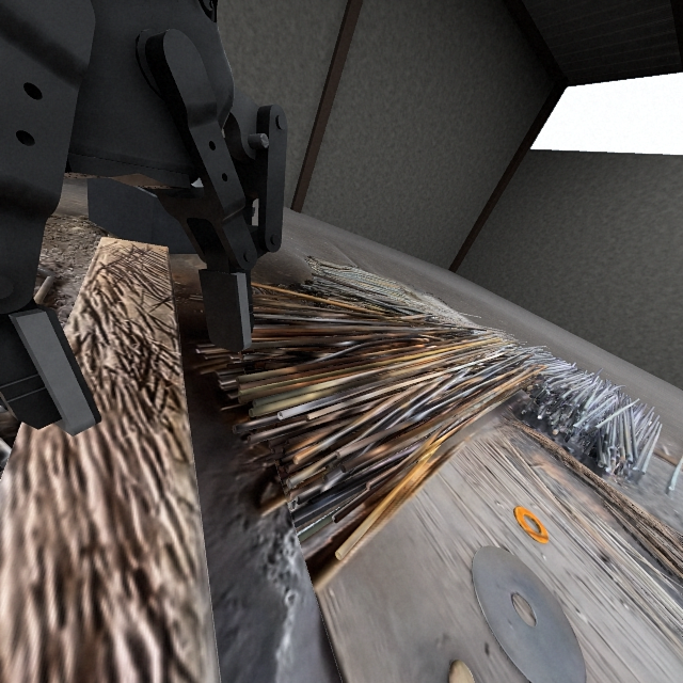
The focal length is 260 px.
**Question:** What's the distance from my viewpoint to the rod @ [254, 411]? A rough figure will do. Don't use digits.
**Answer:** seven inches

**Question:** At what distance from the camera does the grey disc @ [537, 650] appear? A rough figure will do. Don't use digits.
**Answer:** eight inches

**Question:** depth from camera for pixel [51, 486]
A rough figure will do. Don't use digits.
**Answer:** four inches

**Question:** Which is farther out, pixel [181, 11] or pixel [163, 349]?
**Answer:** pixel [163, 349]

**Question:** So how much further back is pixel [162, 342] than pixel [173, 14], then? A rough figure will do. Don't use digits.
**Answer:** five inches

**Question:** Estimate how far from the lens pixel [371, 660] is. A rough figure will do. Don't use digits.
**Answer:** six inches

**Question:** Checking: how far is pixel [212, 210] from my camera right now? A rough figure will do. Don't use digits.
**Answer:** four inches

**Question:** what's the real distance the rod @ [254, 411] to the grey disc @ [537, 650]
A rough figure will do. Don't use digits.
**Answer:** eleven inches

